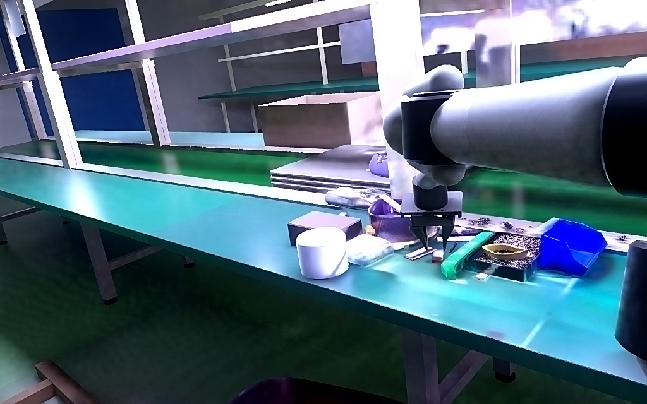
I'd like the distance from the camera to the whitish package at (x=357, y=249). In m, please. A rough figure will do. 0.9
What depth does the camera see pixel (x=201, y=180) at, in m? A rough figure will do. 1.8
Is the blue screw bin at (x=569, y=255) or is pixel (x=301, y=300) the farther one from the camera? pixel (x=301, y=300)
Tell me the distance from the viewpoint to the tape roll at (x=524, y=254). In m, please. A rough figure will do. 0.8
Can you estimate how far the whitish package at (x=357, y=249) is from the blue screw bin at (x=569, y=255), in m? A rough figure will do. 0.4
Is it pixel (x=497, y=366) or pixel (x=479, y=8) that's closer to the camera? pixel (x=479, y=8)
